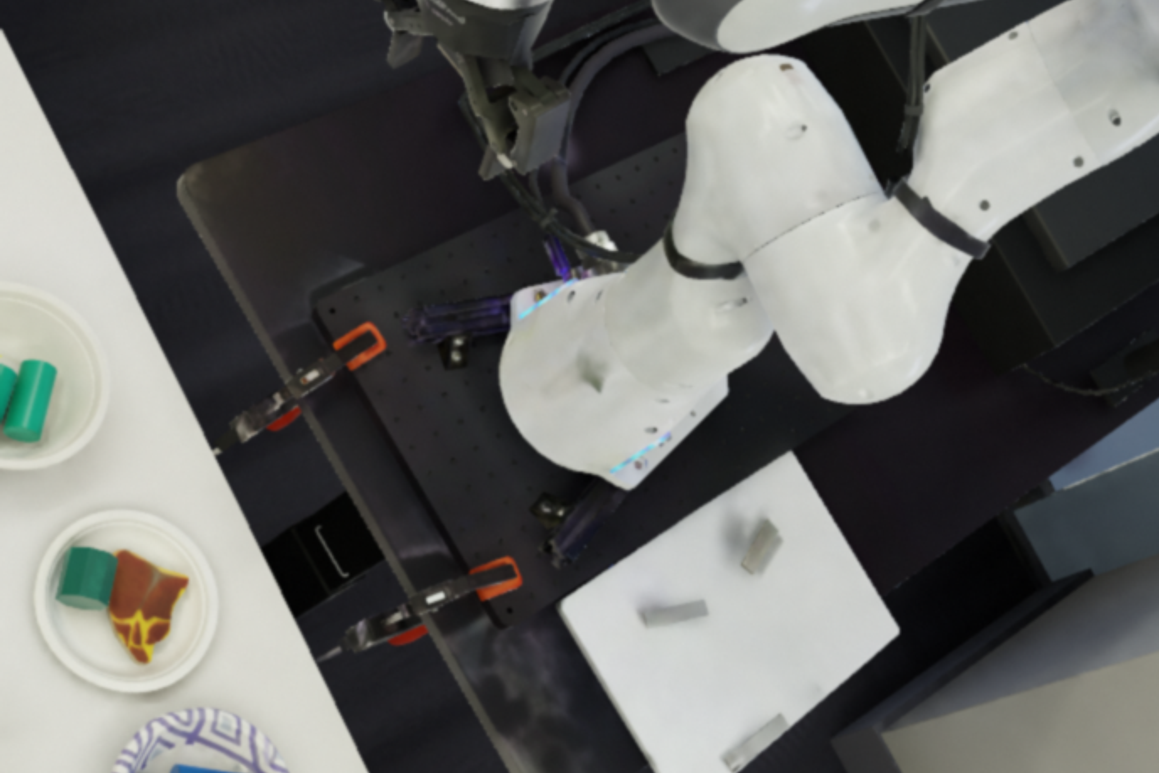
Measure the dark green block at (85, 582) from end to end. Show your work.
True span: about 5.1 cm
Opposite edges: (80, 609), (93, 547)
Span in pixels = sqrt((93 - 80)^2 + (609 - 547)^2) = 63 px
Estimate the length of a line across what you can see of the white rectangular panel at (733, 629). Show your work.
True span: about 20.0 cm
Opposite edges: (668, 527), (793, 723)
Span in pixels = sqrt((793 - 668)^2 + (723 - 527)^2) = 232 px
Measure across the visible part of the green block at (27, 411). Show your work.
True span: about 6.6 cm
Opposite edges: (20, 441), (40, 360)
Span in pixels = sqrt((40 - 20)^2 + (441 - 360)^2) = 83 px
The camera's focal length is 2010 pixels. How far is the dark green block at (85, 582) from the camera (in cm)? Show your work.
Distance from the camera = focal length * true span / span in pixels = 2010 * 5.1 / 63 = 162.7 cm
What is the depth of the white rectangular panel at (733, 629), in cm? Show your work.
Distance from the camera = focal length * true span / span in pixels = 2010 * 20.0 / 232 = 173.3 cm
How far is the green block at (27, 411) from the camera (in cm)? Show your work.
Distance from the camera = focal length * true span / span in pixels = 2010 * 6.6 / 83 = 159.8 cm
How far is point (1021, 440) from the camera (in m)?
1.990
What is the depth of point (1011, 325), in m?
1.958
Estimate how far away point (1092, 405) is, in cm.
206.1
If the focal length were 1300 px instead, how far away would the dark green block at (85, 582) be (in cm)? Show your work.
Distance from the camera = focal length * true span / span in pixels = 1300 * 5.1 / 63 = 105.2 cm
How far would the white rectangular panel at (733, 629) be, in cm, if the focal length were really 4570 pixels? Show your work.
Distance from the camera = focal length * true span / span in pixels = 4570 * 20.0 / 232 = 394.0 cm
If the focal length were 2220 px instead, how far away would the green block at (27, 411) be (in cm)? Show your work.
Distance from the camera = focal length * true span / span in pixels = 2220 * 6.6 / 83 = 176.5 cm
